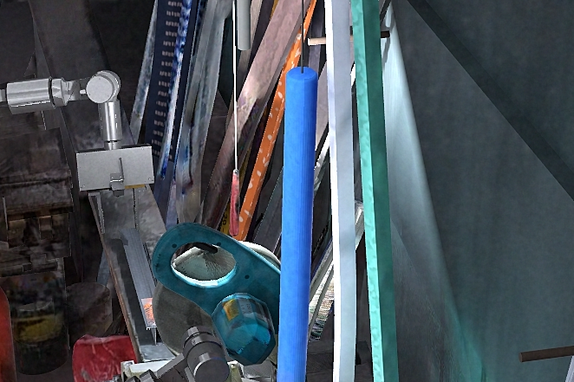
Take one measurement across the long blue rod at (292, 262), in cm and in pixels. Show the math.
True size ≈ 4.5 cm
Edges: (281, 262), (311, 263)
Size in pixels = √((311 - 281)² + (263 - 262)²) = 30 px
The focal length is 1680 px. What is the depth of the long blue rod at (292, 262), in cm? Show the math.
Distance from the camera = focal length × true size / size in pixels = 1680 × 4.5 / 30 = 252.0 cm
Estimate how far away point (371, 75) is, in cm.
240.0
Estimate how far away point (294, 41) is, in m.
3.514
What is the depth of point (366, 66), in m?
2.385
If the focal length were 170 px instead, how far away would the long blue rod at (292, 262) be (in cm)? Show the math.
Distance from the camera = focal length × true size / size in pixels = 170 × 4.5 / 30 = 25.5 cm
